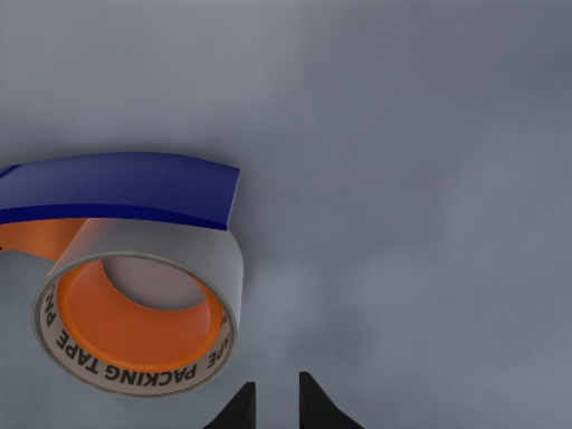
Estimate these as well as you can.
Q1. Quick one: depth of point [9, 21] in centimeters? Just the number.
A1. 17.2

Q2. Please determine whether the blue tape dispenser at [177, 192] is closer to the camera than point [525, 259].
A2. yes

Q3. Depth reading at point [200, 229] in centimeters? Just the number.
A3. 18.9

